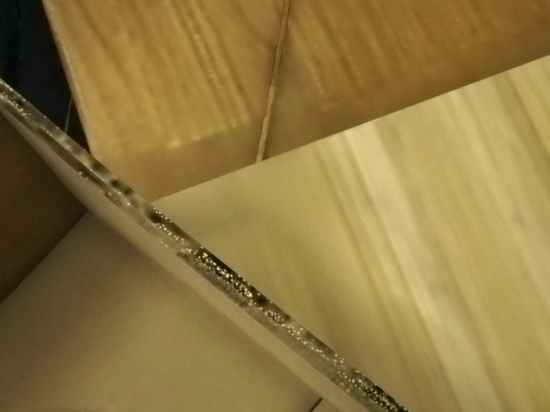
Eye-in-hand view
- Camera-to-pixel (x=444, y=46) range?
A: 0.425 meters B: 0.209 meters C: 0.862 meters
- A
- I need to know which of pixel (x=375, y=20) and pixel (x=545, y=185) is farther from the camera.
A: pixel (x=545, y=185) B: pixel (x=375, y=20)
- B
- How far is pixel (x=62, y=334) from me, looking through this camera?
A: 0.292 meters B: 0.119 meters C: 0.186 meters D: 0.076 meters
- A
- Let me know the depth of pixel (x=274, y=291).
A: 0.164 meters B: 0.301 meters C: 0.552 meters
- B
